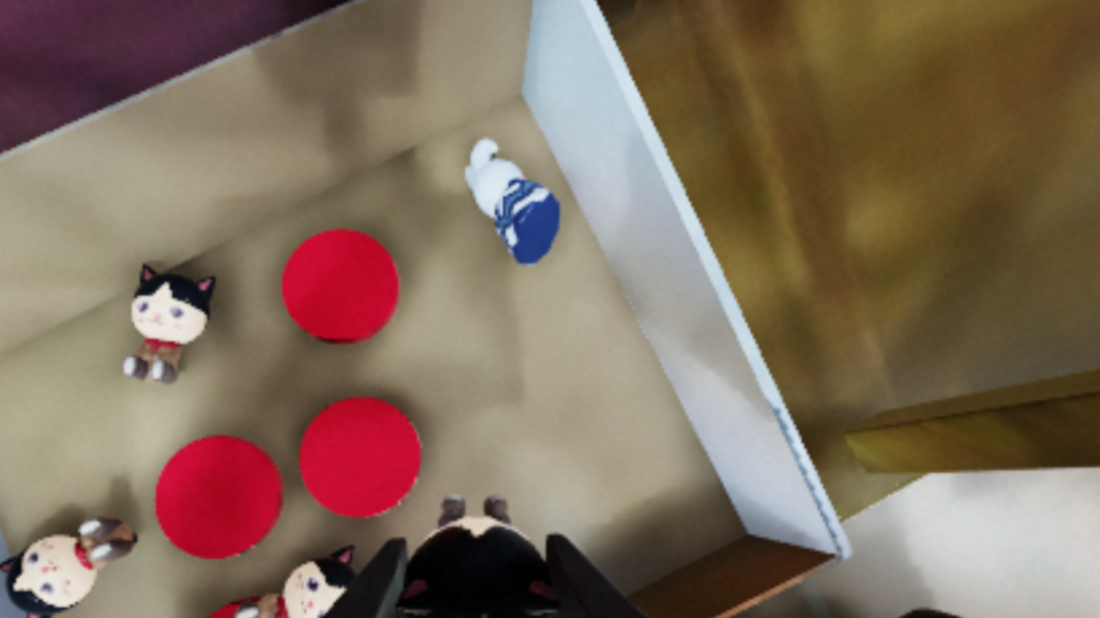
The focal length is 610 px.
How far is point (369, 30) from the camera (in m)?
0.183
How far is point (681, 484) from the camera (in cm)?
23.6
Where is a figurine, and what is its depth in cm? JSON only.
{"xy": [36, 584], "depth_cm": 20.3}
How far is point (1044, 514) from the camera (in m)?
0.610
